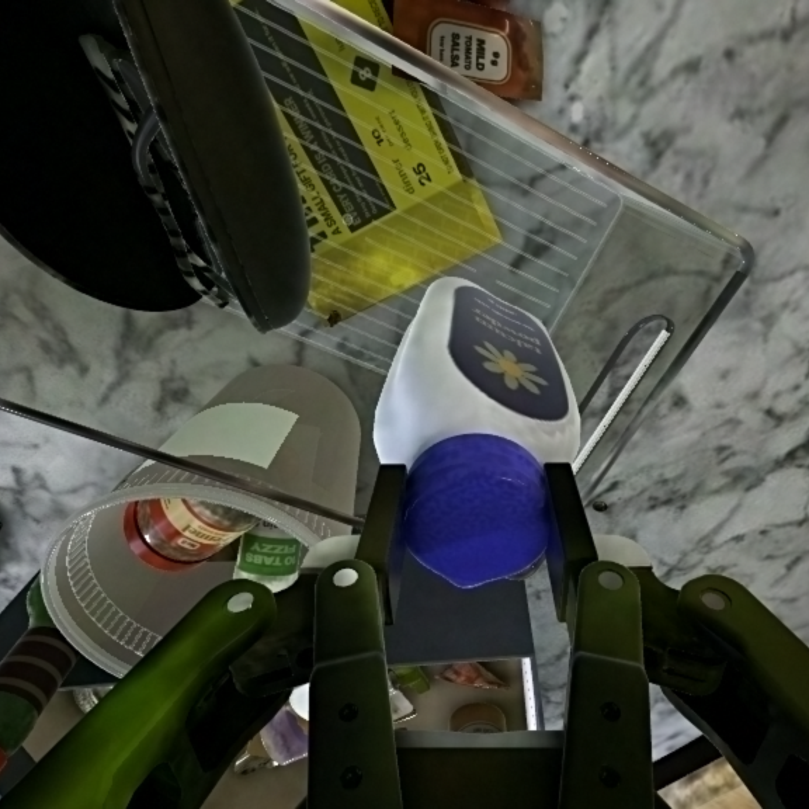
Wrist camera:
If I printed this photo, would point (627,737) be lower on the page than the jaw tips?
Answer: yes
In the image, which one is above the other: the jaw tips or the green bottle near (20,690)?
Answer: the jaw tips
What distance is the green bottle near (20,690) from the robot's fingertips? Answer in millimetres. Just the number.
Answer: 215
